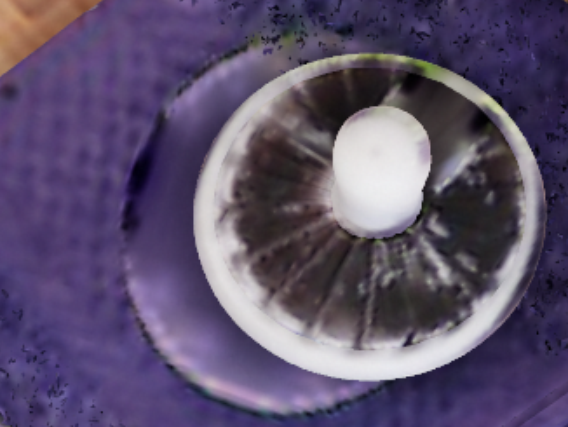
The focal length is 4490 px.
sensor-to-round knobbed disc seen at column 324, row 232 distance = 605 millimetres
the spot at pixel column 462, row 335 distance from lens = 599 millimetres
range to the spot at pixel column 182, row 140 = 628 millimetres
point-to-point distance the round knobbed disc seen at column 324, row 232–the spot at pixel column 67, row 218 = 40 millimetres
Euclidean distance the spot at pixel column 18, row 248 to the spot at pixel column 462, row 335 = 66 millimetres
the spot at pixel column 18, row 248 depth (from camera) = 622 millimetres
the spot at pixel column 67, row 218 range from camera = 623 millimetres
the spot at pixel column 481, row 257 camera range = 604 millimetres
